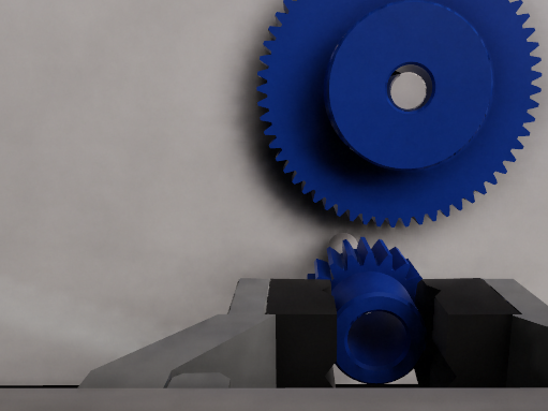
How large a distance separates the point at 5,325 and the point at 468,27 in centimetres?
13.2

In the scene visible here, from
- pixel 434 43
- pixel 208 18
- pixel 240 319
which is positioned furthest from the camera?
pixel 208 18

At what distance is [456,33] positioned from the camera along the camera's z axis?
0.10 m

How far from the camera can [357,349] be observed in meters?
0.08

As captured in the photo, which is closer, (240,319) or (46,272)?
(240,319)

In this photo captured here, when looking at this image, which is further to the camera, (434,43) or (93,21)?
(93,21)

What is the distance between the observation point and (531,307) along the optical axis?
0.07 meters

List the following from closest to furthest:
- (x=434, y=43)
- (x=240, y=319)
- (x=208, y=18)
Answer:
(x=240, y=319) → (x=434, y=43) → (x=208, y=18)

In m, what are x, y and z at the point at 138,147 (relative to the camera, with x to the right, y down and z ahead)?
(-0.033, -0.014, 0.124)

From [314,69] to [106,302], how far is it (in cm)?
7.9

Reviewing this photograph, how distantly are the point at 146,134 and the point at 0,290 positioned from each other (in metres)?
0.06

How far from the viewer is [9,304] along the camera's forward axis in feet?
0.44

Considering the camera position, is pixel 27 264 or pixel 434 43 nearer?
pixel 434 43

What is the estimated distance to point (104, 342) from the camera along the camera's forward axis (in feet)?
0.44

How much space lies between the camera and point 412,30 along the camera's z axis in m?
0.10

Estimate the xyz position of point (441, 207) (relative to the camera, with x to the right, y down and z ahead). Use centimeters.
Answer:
(3.9, 0.0, 11.4)

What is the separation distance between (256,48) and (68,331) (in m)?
0.09

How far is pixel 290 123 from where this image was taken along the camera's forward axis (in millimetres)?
111

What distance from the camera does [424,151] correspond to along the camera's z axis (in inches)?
3.98

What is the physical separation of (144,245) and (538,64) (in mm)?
106

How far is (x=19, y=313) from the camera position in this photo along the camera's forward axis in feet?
0.44

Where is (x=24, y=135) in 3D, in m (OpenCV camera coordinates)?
(-0.060, -0.017, 0.124)

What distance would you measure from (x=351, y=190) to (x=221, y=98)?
3.8 cm
